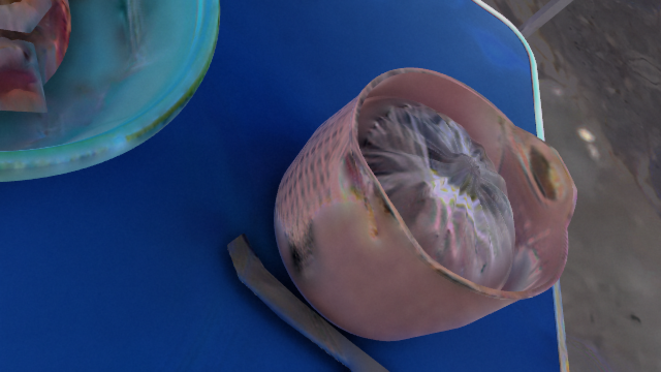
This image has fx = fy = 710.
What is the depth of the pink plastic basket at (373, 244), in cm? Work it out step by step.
Actual span ~ 16.6 cm
Edge pixels: (310, 138), (528, 298)
Span in the image = sqrt((528 - 310)**2 + (298 - 138)**2) = 270 px
Distance from the camera = focal length * actual span / span in the image = 710 * 16.6 / 270 = 43.7 cm
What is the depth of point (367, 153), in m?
0.44
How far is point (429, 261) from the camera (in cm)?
38.6
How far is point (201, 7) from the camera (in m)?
0.42
